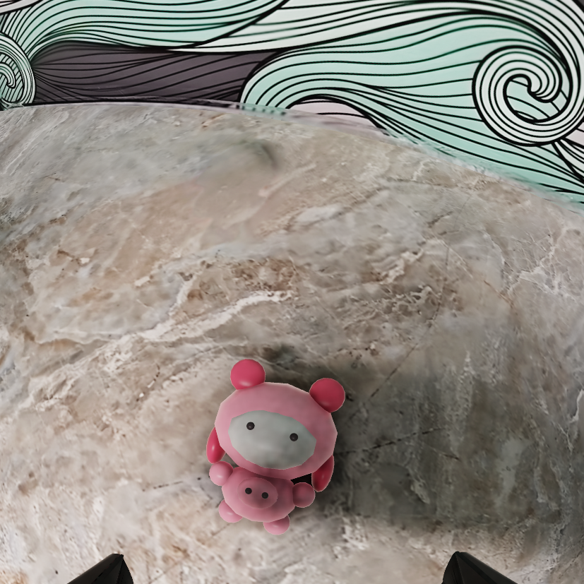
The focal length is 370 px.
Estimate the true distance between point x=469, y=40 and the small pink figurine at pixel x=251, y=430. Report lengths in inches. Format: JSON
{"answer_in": 13.0}
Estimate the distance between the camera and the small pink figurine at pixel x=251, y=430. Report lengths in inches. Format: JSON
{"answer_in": 5.5}
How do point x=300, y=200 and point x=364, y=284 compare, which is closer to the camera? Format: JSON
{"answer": "point x=364, y=284"}
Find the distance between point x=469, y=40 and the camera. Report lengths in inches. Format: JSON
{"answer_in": 9.3}
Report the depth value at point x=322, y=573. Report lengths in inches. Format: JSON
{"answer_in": 5.6}
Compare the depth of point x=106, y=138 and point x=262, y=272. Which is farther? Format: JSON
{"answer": "point x=106, y=138"}
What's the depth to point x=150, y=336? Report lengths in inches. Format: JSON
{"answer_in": 8.1}
